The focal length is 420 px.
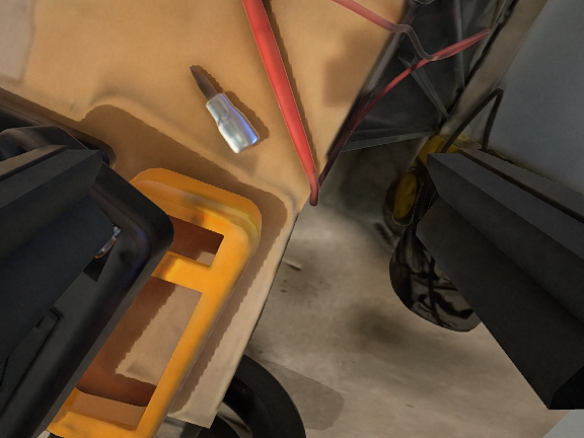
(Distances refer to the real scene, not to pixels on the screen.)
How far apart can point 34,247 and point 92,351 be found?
169 millimetres

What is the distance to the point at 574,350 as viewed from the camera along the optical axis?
0.05m

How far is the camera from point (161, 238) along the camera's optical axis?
19.4 centimetres

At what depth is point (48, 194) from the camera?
7.2 cm

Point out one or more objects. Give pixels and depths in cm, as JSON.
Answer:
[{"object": "yellow-orange holster", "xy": [239, 222], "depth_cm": 22.0}, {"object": "red test probe", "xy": [289, 114], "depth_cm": 22.1}]

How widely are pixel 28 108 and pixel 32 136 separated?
5.2cm

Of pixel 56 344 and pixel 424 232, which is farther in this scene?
pixel 56 344

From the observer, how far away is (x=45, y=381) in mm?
217

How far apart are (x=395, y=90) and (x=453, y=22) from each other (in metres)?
0.11

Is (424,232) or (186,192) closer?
(424,232)

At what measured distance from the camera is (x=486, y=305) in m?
0.07

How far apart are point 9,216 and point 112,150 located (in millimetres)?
183

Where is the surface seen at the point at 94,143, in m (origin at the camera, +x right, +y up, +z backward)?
(-0.106, 0.041, -0.223)

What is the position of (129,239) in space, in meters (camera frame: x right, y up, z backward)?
(-0.071, -0.009, -0.182)

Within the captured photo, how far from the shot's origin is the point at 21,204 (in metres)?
0.07

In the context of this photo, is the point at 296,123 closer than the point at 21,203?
No

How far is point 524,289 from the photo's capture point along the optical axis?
6.5cm

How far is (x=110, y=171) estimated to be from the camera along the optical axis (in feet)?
0.66
